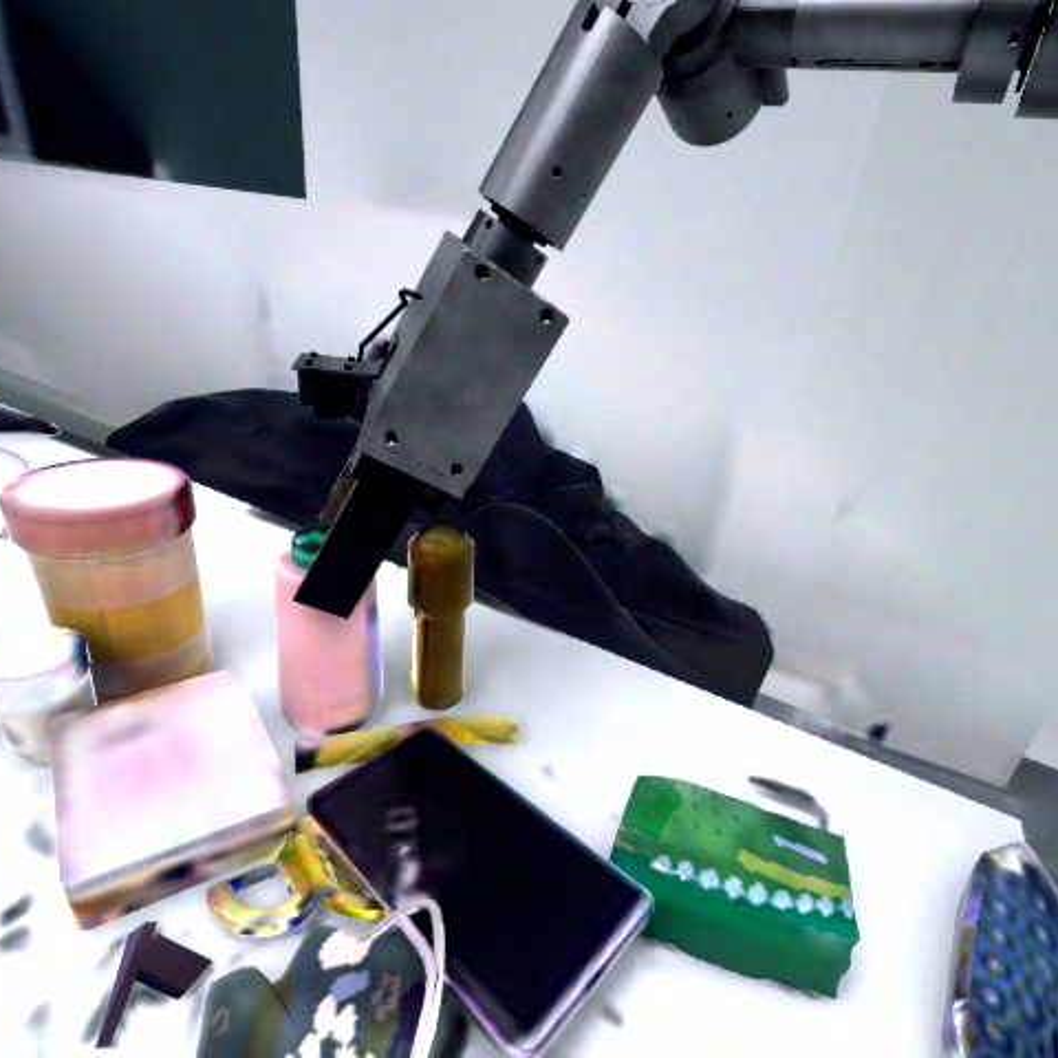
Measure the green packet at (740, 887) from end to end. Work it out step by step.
Physical size ≈ 10.6 cm
Edge pixels: (613, 842), (857, 929)
Apparent size = √((857 − 613)² + (929 − 842)²) = 259 px
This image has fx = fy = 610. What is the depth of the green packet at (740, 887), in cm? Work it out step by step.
Distance = focal length × physical size ÷ apparent size = 610 × 10.6 ÷ 259 = 25.0 cm
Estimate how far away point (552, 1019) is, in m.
0.214
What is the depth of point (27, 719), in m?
0.286
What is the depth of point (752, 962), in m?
0.258
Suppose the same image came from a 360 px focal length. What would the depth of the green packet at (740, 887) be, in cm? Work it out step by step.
Distance = focal length × physical size ÷ apparent size = 360 × 10.6 ÷ 259 = 14.7 cm
